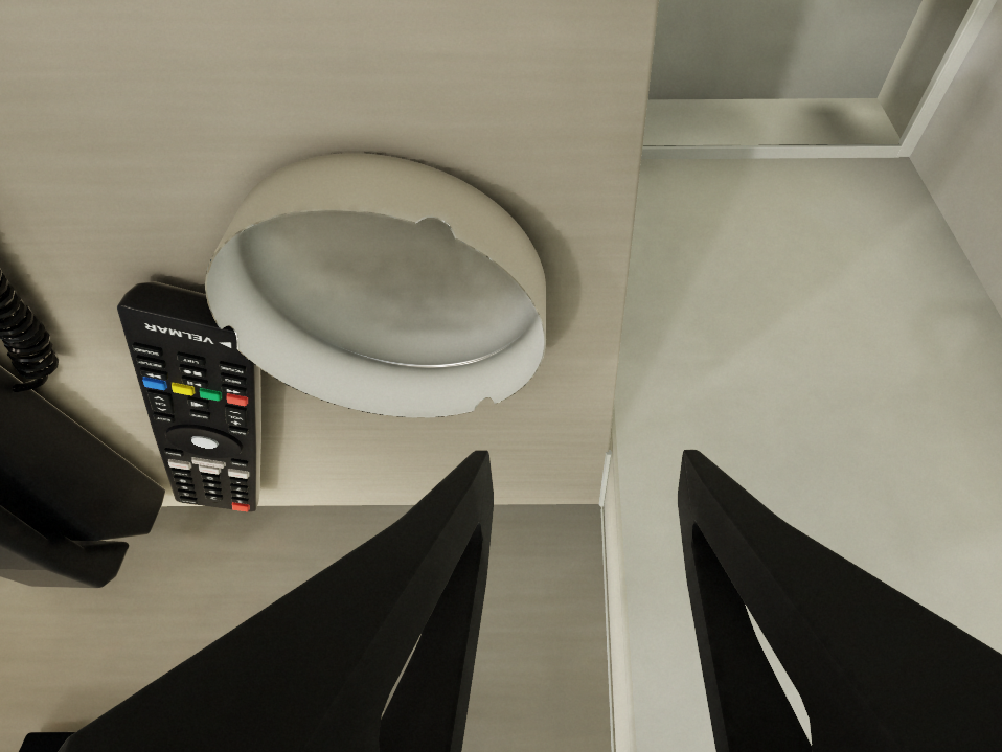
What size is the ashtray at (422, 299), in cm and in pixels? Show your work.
Physical span ~ 11.4 cm
Edges: (225, 233), (545, 340)
Apparent span = sqrt((545 - 225)**2 + (340 - 233)**2) = 337 px
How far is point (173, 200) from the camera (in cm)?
18.5
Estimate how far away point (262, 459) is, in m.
0.347
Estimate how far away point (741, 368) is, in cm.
37.4
